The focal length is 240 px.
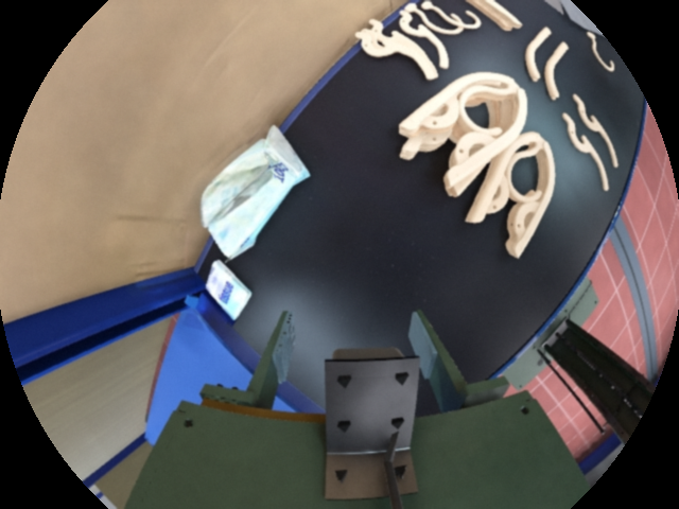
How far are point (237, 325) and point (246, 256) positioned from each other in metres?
0.103

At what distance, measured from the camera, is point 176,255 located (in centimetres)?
26.6

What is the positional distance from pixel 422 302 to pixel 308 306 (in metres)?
0.129

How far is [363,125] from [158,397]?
77.3 centimetres

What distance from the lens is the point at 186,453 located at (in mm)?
48

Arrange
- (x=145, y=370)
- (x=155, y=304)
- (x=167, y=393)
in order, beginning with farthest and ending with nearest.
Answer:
(x=167, y=393), (x=145, y=370), (x=155, y=304)

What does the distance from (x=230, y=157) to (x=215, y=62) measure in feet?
0.389

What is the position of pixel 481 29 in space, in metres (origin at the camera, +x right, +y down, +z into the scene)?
(0.180, -0.287, 0.162)

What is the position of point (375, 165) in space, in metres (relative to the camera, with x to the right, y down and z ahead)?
(0.036, -0.090, 0.228)

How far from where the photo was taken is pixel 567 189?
0.175m

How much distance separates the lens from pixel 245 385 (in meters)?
0.319

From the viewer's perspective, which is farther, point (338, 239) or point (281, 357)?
point (338, 239)

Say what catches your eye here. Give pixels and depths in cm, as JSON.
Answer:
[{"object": "cream hooked bar", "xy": [389, 45], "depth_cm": 18.8}, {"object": "light blue tissue pack", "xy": [263, 167], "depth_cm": 21.1}, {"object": "small tissue packet", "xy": [228, 292], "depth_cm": 26.9}, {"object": "curved cream bar", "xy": [552, 93], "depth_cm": 15.1}]

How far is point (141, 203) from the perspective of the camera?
16.4cm

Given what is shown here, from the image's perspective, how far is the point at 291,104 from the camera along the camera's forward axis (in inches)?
9.56

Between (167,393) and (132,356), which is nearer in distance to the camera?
(132,356)

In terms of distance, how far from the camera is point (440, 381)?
10.9 centimetres

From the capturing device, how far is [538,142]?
0.163 m
